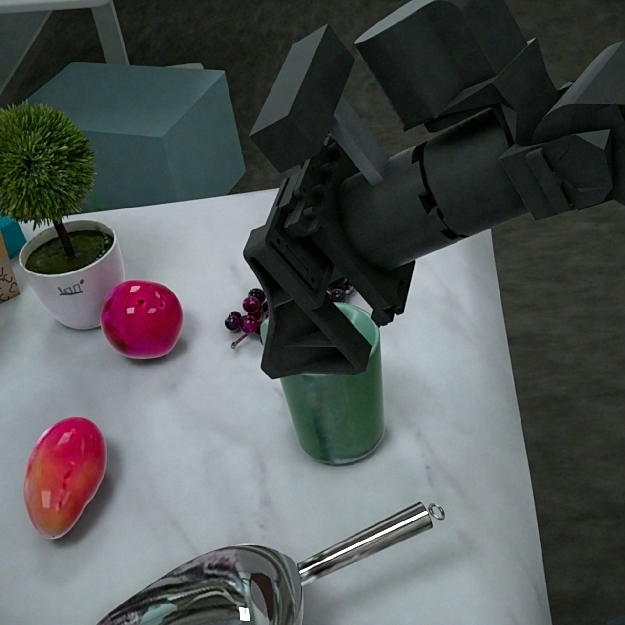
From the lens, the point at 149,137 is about 225.2 cm away.
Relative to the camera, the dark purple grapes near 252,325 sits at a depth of 94.0 cm.
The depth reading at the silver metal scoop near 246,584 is 72.0 cm.
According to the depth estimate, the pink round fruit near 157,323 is 91.7 cm from the camera.
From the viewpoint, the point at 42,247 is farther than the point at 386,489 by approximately 21.5 cm.
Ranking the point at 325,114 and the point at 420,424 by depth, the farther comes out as the point at 420,424.
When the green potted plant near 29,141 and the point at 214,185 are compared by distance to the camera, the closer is the green potted plant near 29,141.
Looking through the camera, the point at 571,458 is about 171.6 cm away.
